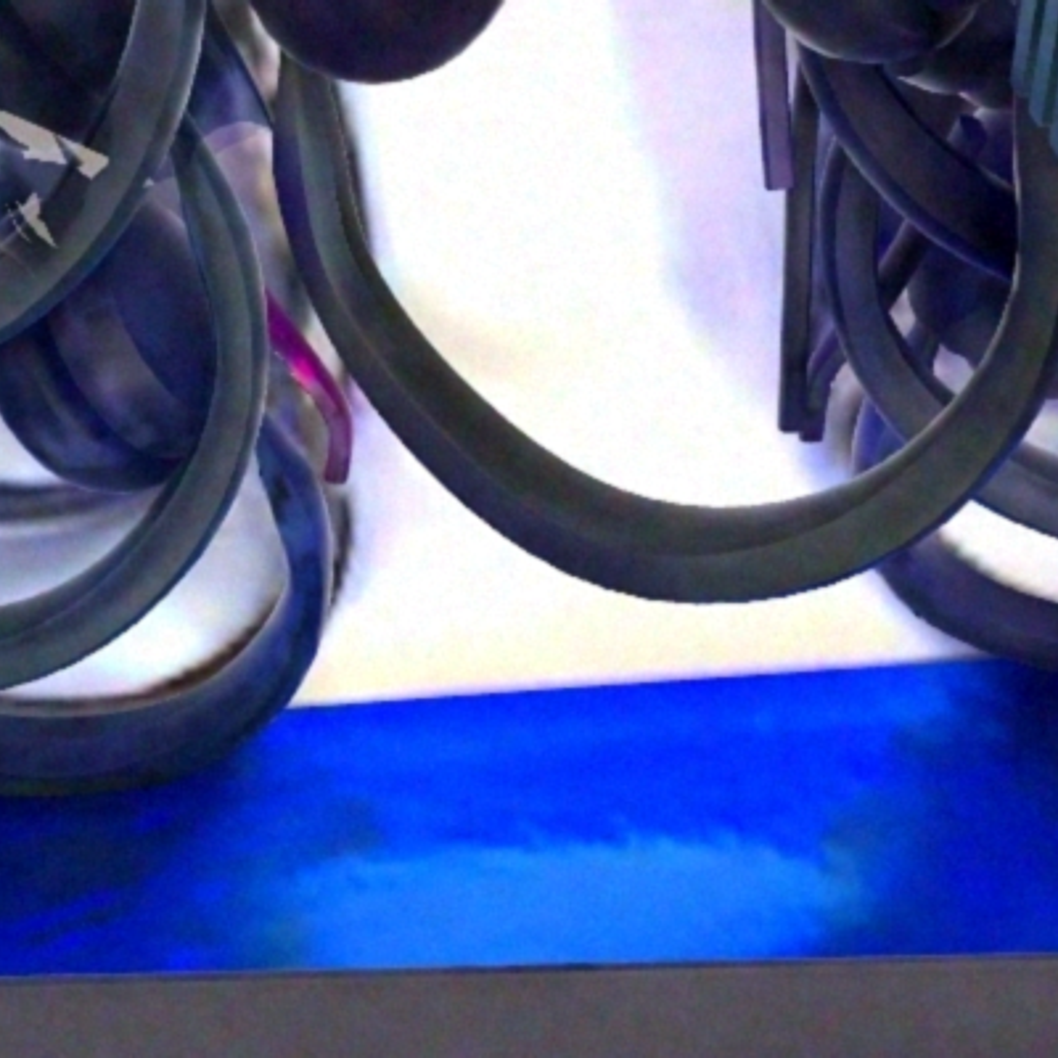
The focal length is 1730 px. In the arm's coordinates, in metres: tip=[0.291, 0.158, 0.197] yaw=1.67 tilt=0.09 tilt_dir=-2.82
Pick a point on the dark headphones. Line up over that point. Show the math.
Dark headphones: at (681, 551)
Where the gripper would land: above the image
Gap right in the image ≈ 0.036 m
Gap up in the image ≈ -0.170 m
Image right, in the arm's axes = (cos(yaw), sin(yaw)) = (cos(1.67), sin(1.67)) = (-0.099, 0.995)
Image up, in the arm's axes = (-sin(yaw), cos(yaw)) = (-0.995, -0.099)
Move = gap right · image right + gap up · image up = 0.036 · (-0.099, 0.995) + (-0.170) · (-0.995, -0.099) = (0.166, 0.053) m
Target = tip + move = (0.291, 0.158) + (0.166, 0.053) = (0.457, 0.211) m
Distance to move = √(0.166² + 0.053²) = 0.174 m
Lined up before moving (within 0.02 m)? 0.174 ≥ 0.02, so no
